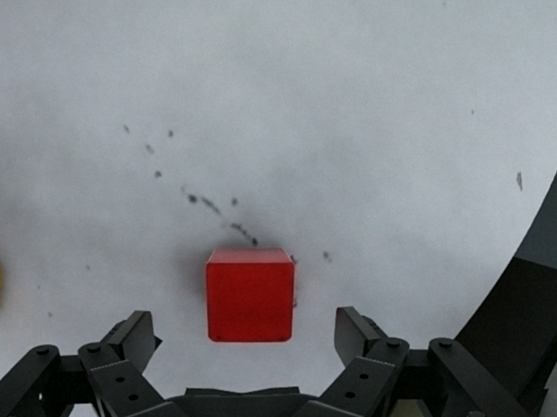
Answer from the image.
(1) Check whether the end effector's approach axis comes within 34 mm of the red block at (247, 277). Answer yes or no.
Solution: Yes.
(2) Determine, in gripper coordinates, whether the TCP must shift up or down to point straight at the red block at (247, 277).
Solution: Up.
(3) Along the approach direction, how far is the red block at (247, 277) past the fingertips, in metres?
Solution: ~0.023 m.
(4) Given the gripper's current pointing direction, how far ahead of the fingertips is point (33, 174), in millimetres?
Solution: ~73 mm.
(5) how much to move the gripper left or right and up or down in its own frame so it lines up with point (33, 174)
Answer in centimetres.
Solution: Left by 16.7 cm; up by 8.0 cm.
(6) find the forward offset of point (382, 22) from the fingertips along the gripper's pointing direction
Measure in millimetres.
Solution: ~71 mm.
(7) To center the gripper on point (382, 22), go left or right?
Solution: Right.
